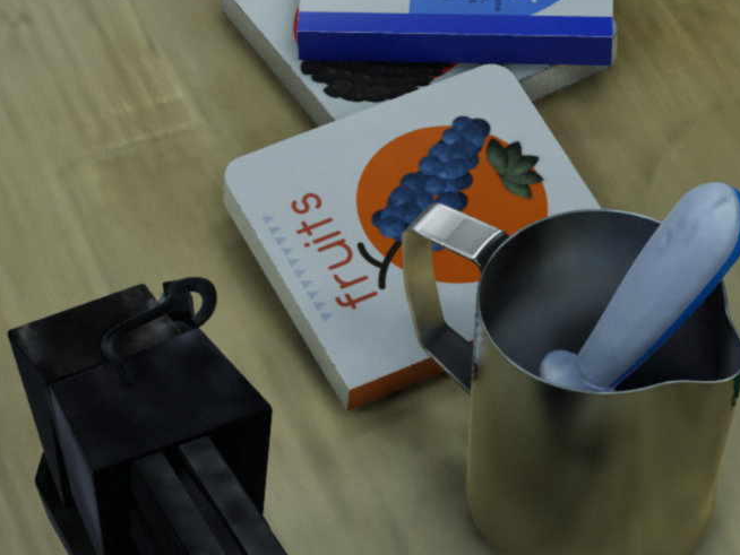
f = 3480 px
I want to know how far the spot at pixel [5, 497] is from the spot at pixel [618, 166].
A: 33.6 centimetres
B: 22.7 centimetres
C: 15.3 centimetres
B
I want to know how far the spot at pixel [625, 93] is from the spot at pixel [366, 510].
A: 11.6 centimetres
B: 7.1 centimetres
C: 19.0 centimetres
D: 31.0 centimetres
C
I want to know how far the spot at pixel [215, 205] is from the spot at pixel [617, 441].
A: 20.2 centimetres
B: 39.6 centimetres
A
Tell me the distance between the camera and the spot at pixel [143, 288].
A: 50.7 centimetres
B: 91.2 centimetres
B
